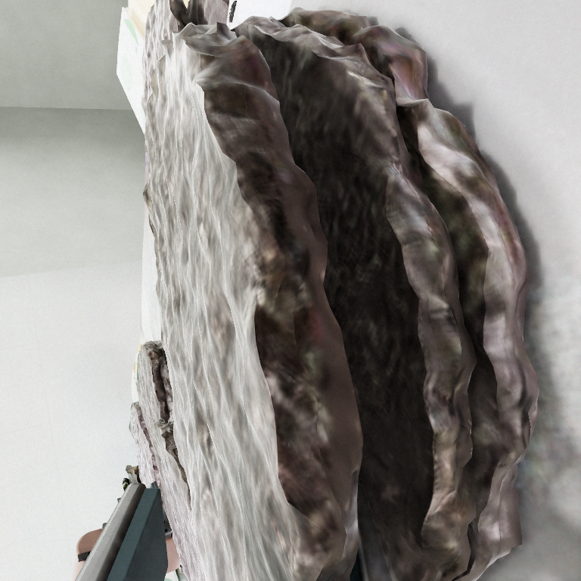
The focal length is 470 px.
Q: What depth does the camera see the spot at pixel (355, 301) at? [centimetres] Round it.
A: 10 centimetres
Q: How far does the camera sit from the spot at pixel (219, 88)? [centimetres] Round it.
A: 8 centimetres
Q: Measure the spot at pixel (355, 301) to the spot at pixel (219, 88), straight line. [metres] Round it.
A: 0.05 metres
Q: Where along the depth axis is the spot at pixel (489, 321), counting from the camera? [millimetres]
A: 86 millimetres
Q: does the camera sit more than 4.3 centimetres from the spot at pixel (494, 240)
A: yes
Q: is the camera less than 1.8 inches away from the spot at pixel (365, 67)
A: no
